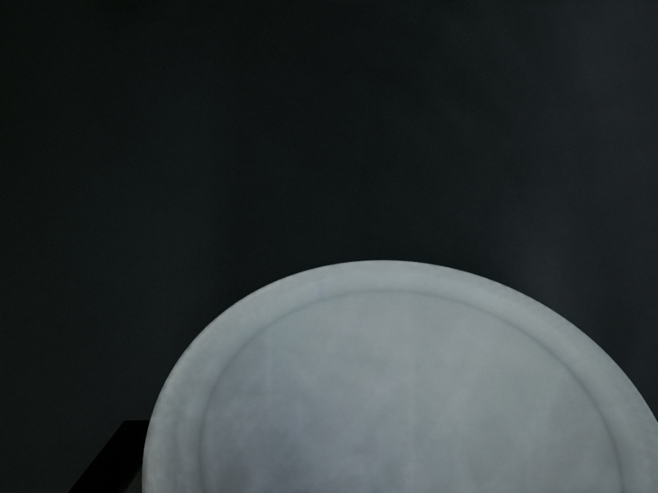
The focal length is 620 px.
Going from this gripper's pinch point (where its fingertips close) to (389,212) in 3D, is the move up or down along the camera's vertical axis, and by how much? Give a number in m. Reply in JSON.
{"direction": "up", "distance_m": 0.046}

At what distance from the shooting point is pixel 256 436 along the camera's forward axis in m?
0.082

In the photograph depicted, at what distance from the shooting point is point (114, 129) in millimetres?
158

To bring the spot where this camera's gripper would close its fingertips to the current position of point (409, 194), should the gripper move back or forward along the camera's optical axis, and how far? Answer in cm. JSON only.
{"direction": "forward", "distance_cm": 5.5}

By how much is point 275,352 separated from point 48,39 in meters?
0.106

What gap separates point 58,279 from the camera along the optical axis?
0.176 metres

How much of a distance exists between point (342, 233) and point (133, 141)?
0.193 feet

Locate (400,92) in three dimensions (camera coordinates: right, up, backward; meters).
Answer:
(0.017, 0.037, -0.151)

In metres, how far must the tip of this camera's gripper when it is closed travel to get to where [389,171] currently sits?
0.077

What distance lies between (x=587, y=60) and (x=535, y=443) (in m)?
0.100

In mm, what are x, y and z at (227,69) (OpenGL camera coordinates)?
(-24, 43, -151)

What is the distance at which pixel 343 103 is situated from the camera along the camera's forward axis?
6.00 inches

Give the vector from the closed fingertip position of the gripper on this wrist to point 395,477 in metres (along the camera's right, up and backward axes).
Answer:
(-0.001, 0.008, 0.028)

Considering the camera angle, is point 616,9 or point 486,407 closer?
point 486,407

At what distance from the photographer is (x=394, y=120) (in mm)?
153

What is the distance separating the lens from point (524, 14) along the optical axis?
142mm

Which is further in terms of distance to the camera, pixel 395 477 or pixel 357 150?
pixel 357 150

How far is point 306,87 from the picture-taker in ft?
0.496

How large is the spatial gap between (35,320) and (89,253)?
2.9 centimetres

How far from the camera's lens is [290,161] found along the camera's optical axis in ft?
0.521

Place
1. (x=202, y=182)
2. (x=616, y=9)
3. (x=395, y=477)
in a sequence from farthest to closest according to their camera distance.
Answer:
(x=202, y=182)
(x=616, y=9)
(x=395, y=477)

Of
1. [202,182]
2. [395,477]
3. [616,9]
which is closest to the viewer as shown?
[395,477]

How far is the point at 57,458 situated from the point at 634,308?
18.2 cm

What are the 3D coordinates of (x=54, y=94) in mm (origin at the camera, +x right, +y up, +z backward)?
(-68, 38, -155)

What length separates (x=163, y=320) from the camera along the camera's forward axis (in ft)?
0.588
